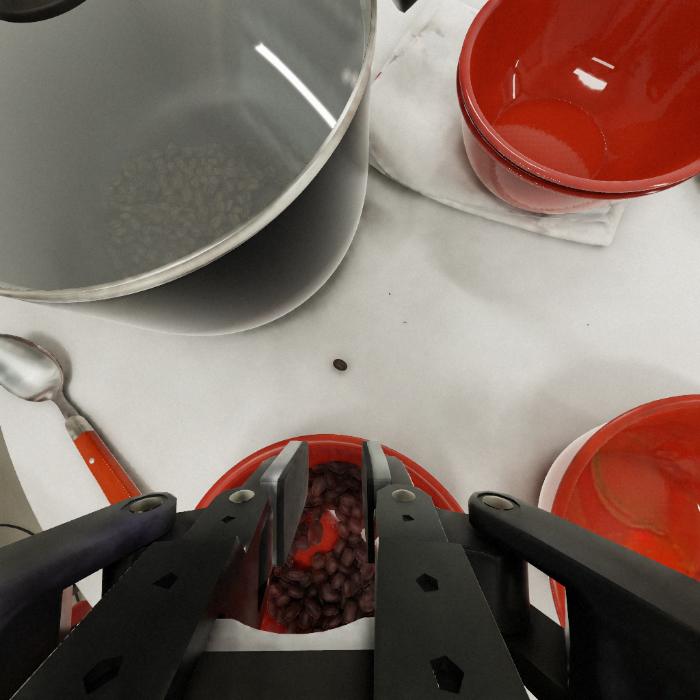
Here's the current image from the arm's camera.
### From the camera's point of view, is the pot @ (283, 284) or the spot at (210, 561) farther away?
The pot @ (283, 284)

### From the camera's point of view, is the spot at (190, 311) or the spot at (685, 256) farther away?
The spot at (685, 256)

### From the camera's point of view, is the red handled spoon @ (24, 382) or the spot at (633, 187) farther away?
The red handled spoon @ (24, 382)

